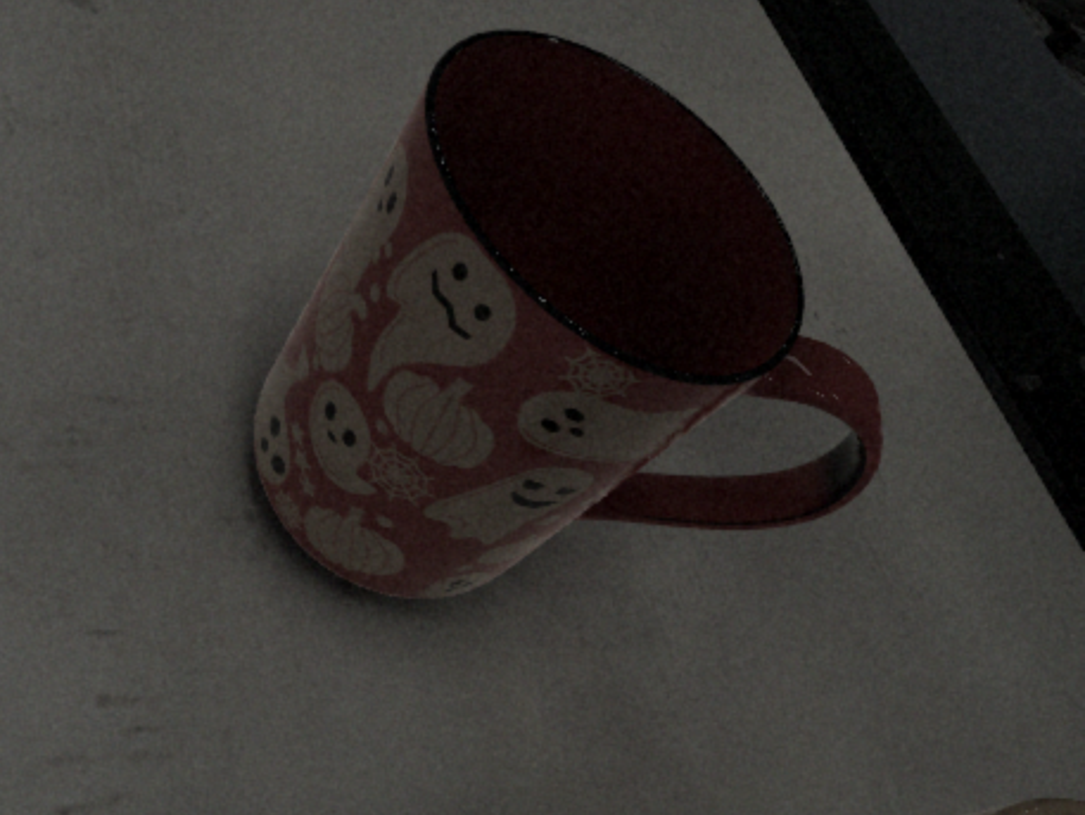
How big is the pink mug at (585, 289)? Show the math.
Physical size ≈ 11.9 cm
Endpoints: (280, 352), (792, 247)
Apparent size = √((792 − 280)² + (352 − 247)²) = 523 px
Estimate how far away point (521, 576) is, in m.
0.26
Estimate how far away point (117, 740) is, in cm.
18.4
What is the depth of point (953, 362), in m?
0.46
